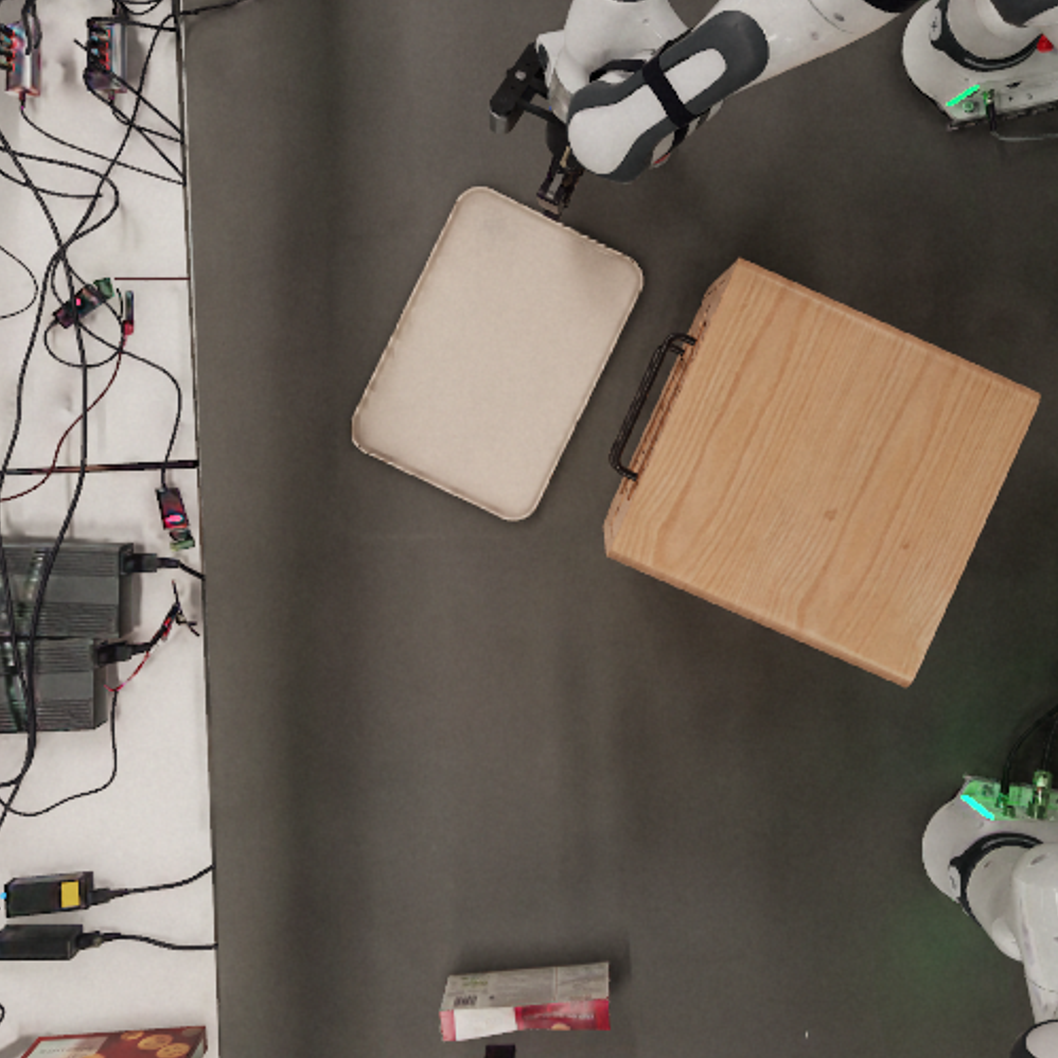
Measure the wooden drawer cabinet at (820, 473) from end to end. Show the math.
Real size: about 39.0 cm
Endpoints: (636, 390), (974, 543)
Size in the image = sqrt((974 - 636)^2 + (543 - 390)^2) = 371 px
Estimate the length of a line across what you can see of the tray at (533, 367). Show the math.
Real size: about 26.6 cm
Endpoints: (405, 309), (589, 398)
Size in the image = sqrt((589 - 405)^2 + (398 - 309)^2) = 204 px
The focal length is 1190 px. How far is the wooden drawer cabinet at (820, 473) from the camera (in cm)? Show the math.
Distance = focal length * real size / size in the image = 1190 * 39.0 / 371 = 125.1 cm
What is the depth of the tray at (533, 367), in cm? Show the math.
Distance = focal length * real size / size in the image = 1190 * 26.6 / 204 = 155.2 cm
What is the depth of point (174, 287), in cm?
156.9
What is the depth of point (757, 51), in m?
0.997
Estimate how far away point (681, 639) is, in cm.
158.1
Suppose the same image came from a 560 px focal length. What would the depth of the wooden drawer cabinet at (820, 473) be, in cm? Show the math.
Distance = focal length * real size / size in the image = 560 * 39.0 / 371 = 58.9 cm
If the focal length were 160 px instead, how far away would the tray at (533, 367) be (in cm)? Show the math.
Distance = focal length * real size / size in the image = 160 * 26.6 / 204 = 20.9 cm
